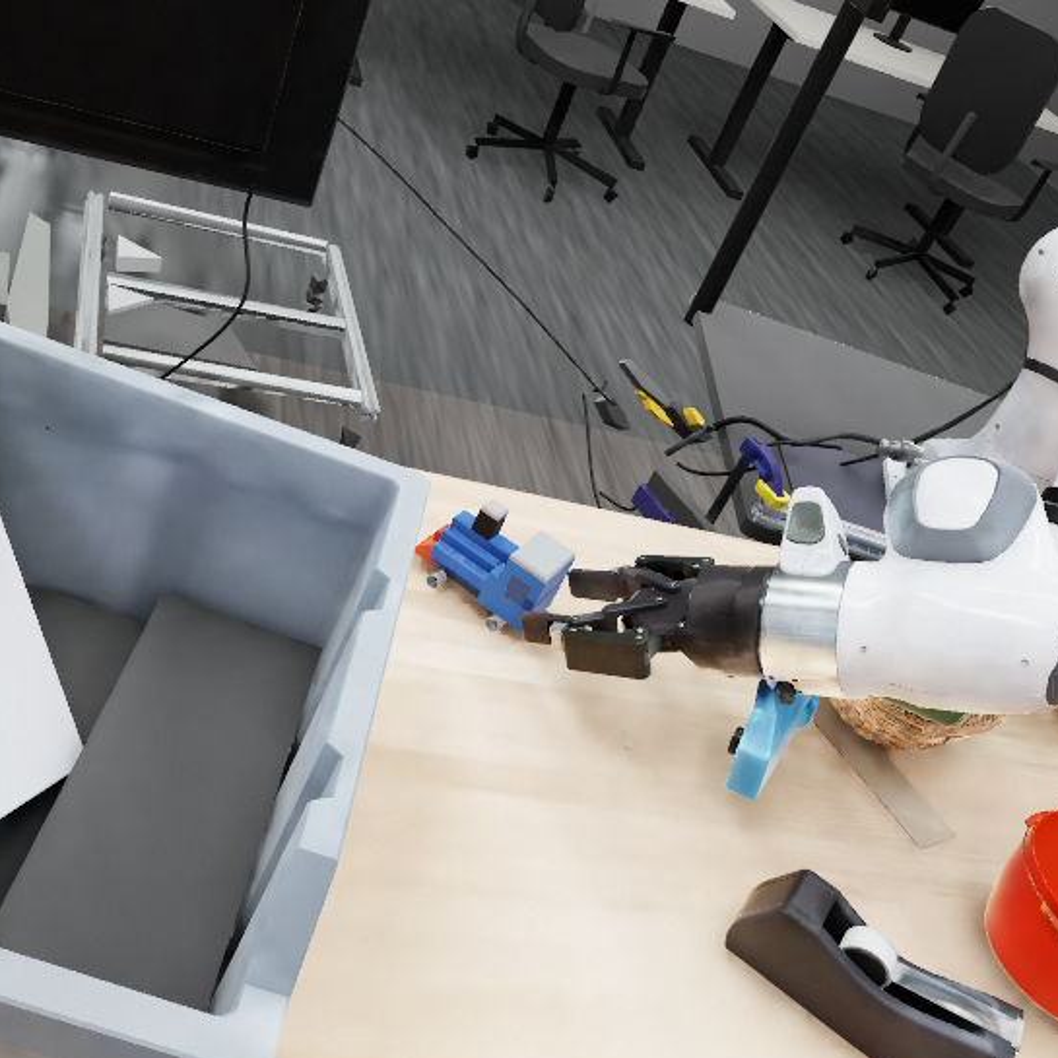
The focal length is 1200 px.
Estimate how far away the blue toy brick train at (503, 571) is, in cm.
88.2
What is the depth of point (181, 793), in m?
0.624
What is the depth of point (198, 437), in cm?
67.3
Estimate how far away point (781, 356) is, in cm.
176.8
